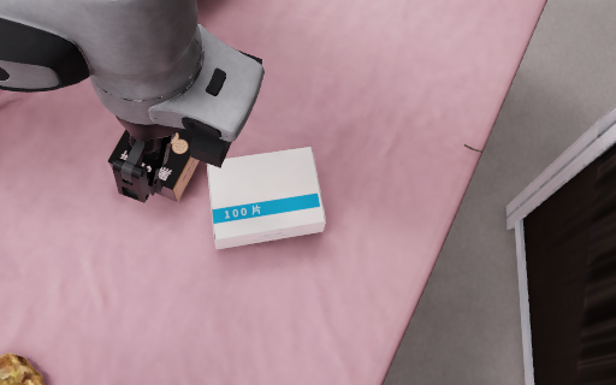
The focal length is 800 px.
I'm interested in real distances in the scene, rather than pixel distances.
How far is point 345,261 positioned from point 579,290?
0.588 m

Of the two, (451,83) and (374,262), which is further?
(451,83)

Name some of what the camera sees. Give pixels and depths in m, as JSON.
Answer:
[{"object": "white box", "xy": [294, 201], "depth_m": 0.916}]

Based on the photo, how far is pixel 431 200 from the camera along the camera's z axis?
0.976 metres

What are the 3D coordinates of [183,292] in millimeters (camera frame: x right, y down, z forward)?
(-144, 116, 926)

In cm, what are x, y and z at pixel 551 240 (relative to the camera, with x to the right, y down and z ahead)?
(45.2, 8.8, 148.7)

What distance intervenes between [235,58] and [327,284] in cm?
39.9

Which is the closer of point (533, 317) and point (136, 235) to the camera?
point (136, 235)

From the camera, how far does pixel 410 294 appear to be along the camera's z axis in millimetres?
941

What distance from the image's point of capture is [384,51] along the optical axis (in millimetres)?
1031

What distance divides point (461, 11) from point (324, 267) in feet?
1.278

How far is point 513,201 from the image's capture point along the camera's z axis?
1.701m

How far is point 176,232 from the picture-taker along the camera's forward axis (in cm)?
94.7

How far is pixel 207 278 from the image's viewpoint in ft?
3.061

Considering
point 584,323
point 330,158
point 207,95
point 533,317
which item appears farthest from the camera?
point 533,317

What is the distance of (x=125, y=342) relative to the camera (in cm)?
90.7

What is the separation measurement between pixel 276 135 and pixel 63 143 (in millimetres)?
258

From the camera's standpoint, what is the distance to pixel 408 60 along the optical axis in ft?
3.376
